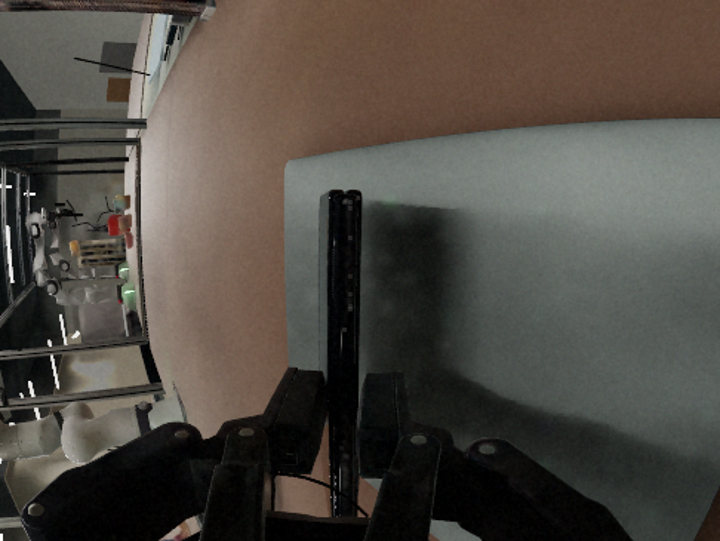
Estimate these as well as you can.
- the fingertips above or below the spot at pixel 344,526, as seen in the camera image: above
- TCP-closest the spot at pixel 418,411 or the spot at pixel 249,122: the spot at pixel 418,411
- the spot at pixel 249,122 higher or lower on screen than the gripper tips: higher
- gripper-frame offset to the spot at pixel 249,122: left 12.5 centimeters, then up 16.8 centimeters, then forward 28.1 centimeters
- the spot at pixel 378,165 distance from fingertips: 11.5 centimeters
